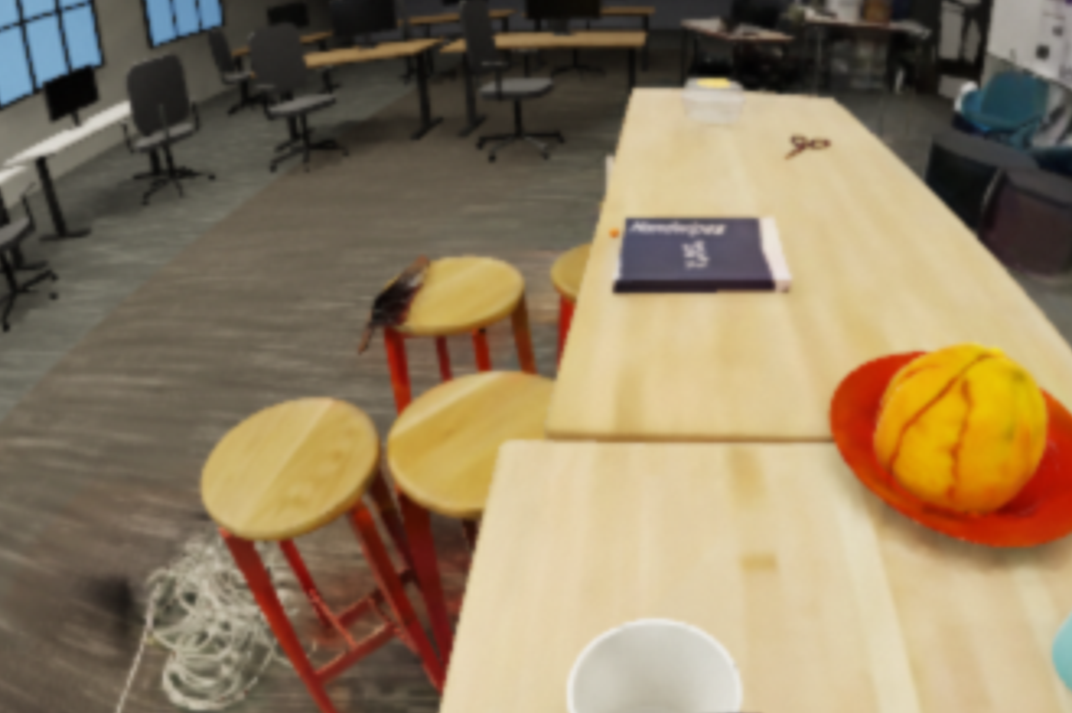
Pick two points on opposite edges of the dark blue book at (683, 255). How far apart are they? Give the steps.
Real size ≈ 20.7 cm
Edge pixels: (619, 255), (782, 255)
Size in the image = 782 - 619 = 163 px
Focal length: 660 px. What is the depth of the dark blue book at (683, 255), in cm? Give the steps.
Distance = focal length * real size / size in the image = 660 * 20.7 / 163 = 83.8 cm
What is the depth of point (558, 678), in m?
0.37
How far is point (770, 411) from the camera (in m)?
0.58
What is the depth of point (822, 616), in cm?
40.3
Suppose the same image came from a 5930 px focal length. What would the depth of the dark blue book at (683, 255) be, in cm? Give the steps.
Distance = focal length * real size / size in the image = 5930 * 20.7 / 163 = 753.1 cm
